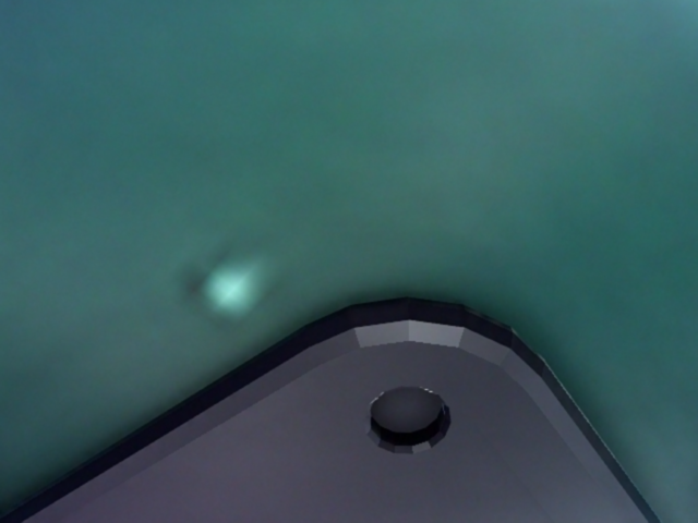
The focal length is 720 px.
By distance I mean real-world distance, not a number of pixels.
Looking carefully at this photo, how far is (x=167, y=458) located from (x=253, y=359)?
0.011m

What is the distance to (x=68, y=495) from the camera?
0.064 metres

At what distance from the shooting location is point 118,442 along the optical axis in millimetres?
64

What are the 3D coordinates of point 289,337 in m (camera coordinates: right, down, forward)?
(-0.005, 0.006, 0.059)

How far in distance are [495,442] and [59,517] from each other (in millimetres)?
39

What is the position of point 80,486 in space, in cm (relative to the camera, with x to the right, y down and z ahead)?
(-2.4, 2.0, 6.3)

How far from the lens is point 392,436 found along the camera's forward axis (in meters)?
0.062

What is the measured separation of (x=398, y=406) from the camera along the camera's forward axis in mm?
61

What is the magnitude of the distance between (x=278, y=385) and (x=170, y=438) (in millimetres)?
11

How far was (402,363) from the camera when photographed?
57 mm

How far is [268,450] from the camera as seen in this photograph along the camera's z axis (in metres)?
0.061

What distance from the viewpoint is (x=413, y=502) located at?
2.51 inches

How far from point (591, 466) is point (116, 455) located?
0.135 ft

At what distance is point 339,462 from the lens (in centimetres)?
6.1

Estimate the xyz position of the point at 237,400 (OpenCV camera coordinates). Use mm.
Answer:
(-9, 11, 59)

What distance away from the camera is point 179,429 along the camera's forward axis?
0.198 feet
